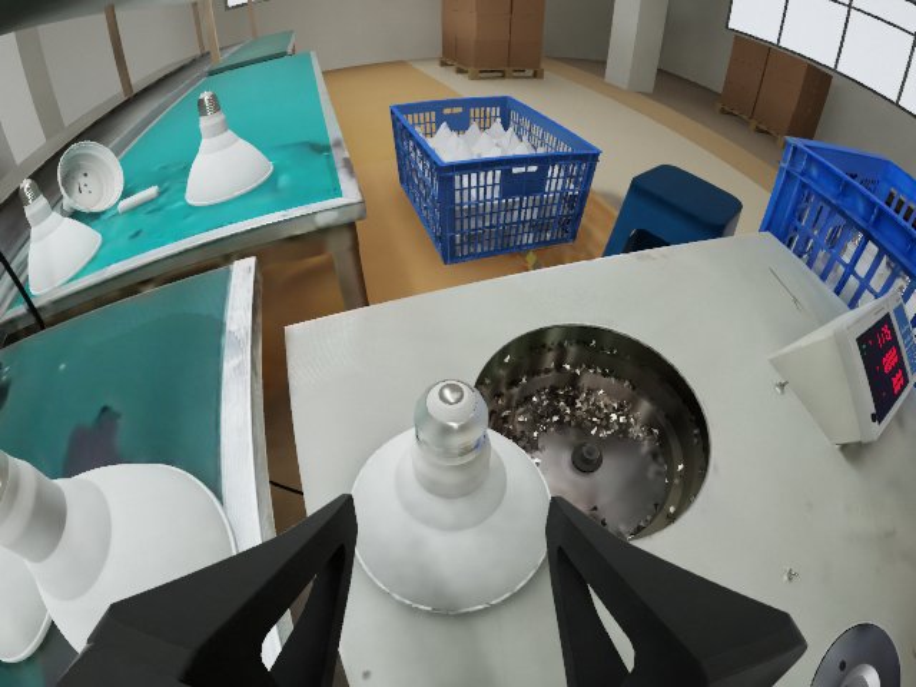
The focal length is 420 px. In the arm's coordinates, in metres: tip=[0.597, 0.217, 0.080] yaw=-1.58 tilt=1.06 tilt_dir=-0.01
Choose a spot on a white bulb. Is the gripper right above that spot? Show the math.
White bulb: pixel (464, 518)
Going straight down, the gripper lands at: (452, 570)
Error right in the picture ≈ 0.005 m
Error up in the picture ≈ 0.019 m
Picture right, in the arm's axes = (cos(yaw), sin(yaw)) = (cos(-1.58), sin(-1.58)) = (-0.009, -1.000)
Picture up, in the arm's axes = (-sin(yaw), cos(yaw)) = (1.000, -0.009)
Move = error right · picture right + error up · picture up = 0.005 · (-0.009, -1.000) + 0.019 · (1.000, -0.009) = (0.019, -0.005) m
Target = tip + move = (0.597, 0.217) + (0.019, -0.005) = (0.616, 0.212) m
Length of the move = √(0.019² + (-0.005)²) = 0.01965 m
Lined up (within 0.02 m)? 0.01965 < 0.02, so yes
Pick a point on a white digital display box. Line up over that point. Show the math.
White digital display box: pixel (873, 349)
Going straight down, the gripper lands at: (452, 570)
Error right in the picture ≈ 0.361 m
Error up in the picture ≈ 0.112 m
Picture right, in the arm's axes = (cos(yaw), sin(yaw)) = (cos(-1.58), sin(-1.58)) = (-0.009, -1.000)
Picture up, in the arm's axes = (-sin(yaw), cos(yaw)) = (1.000, -0.009)
Move = error right · picture right + error up · picture up = 0.361 · (-0.009, -1.000) + 0.112 · (1.000, -0.009) = (0.109, -0.362) m
Target = tip + move = (0.597, 0.217) + (0.109, -0.362) = (0.706, -0.145) m
Length of the move = √(0.109² + (-0.362)²) = 0.378 m
Already lined up (within 0.02 m)? 0.378 ≥ 0.02, so no
